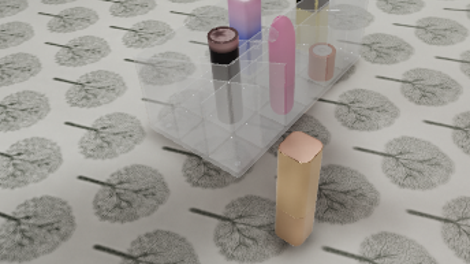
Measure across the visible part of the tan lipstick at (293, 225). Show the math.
Physical span: about 2.3 cm
Edges: (274, 225), (312, 225)
Span in the image = 312 - 274 = 38 px
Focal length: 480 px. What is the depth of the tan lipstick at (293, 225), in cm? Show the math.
Depth = focal length * physical span / span in the image = 480 * 2.3 / 38 = 29.1 cm
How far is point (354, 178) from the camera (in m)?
0.330
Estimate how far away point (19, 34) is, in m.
0.475
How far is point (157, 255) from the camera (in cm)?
29.1
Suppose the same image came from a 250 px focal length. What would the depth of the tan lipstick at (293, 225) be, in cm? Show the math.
Depth = focal length * physical span / span in the image = 250 * 2.3 / 38 = 15.1 cm
